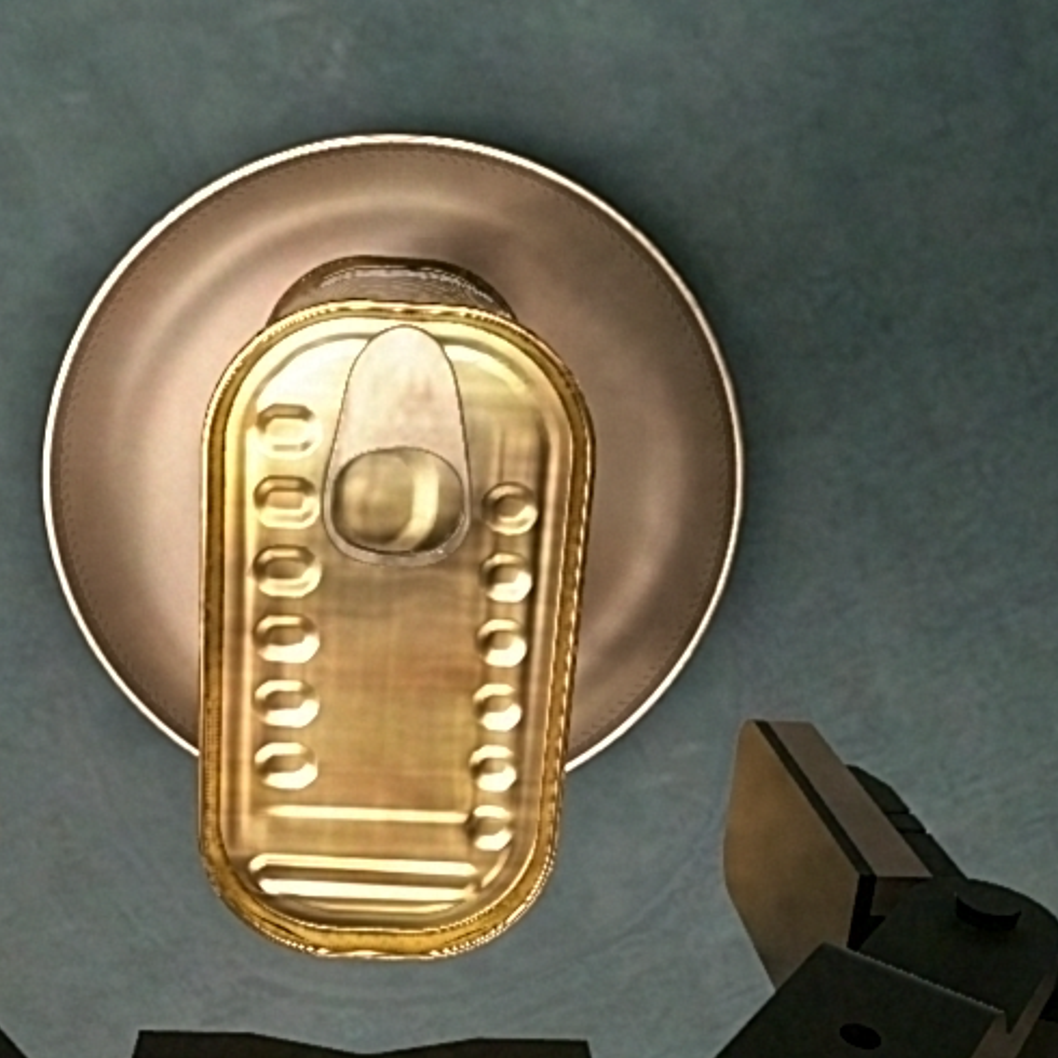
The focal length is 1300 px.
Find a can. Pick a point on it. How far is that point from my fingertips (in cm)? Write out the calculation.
Where the fingertips would meet: pixel (365, 759), depth: about 15.5 cm
Can: pixel (426, 564), depth: about 18.2 cm
Forward = object depth - fingertip depth = 18.2 - 15.5 = 2.7 cm
Right of the fingertips: about 0.7 cm
Down from the fingertips: about -2.3 cm
Straight-line distance = sqrt(forward^2 + right^2 + down^2) = sqrt(2.7^2 + 0.7^2 + (-2.3)^2) = 3.6 cm
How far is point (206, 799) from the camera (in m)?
0.190
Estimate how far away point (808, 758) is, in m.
0.136
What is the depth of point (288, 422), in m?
0.177
